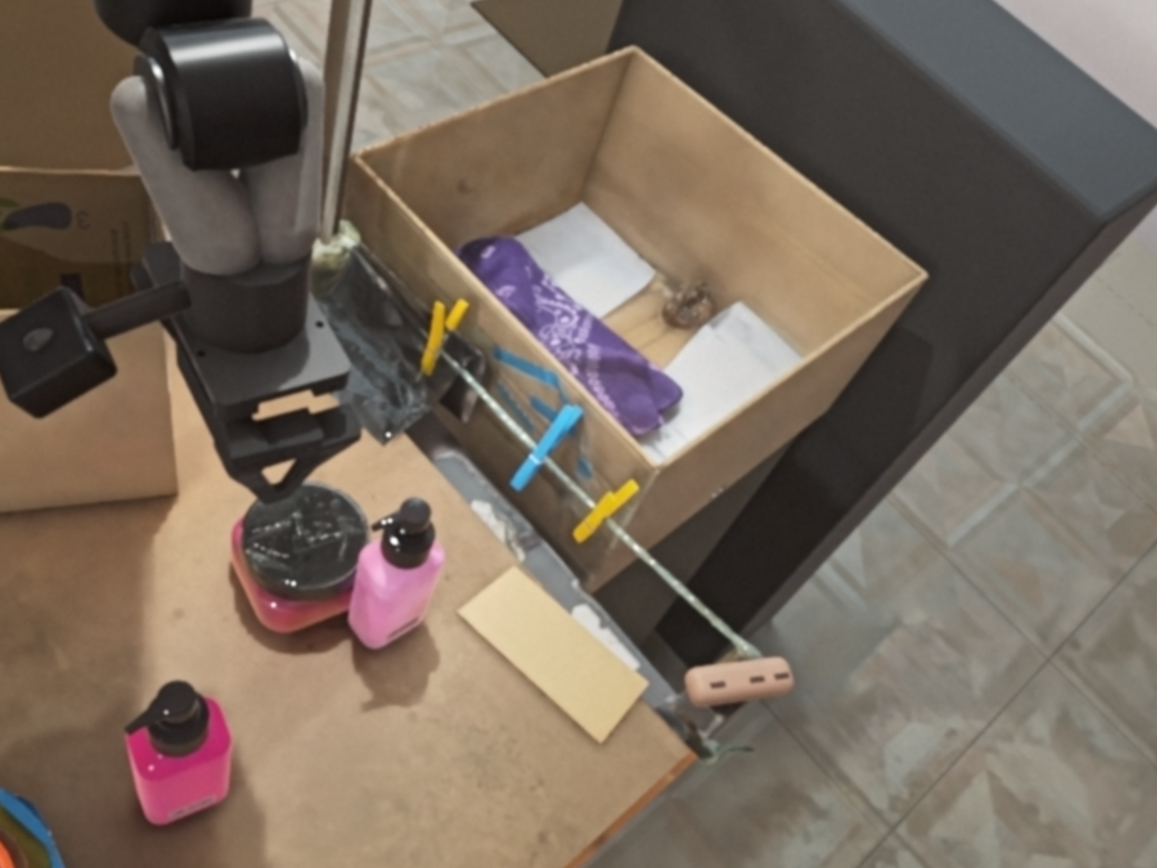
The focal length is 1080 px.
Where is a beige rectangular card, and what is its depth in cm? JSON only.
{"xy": [506, 614], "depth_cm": 85.9}
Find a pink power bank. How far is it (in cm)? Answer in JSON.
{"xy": [776, 681], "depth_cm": 84.0}
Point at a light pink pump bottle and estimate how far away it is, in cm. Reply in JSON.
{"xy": [388, 606], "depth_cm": 75.5}
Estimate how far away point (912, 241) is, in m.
1.208
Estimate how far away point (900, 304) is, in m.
1.133
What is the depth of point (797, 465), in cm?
150.0
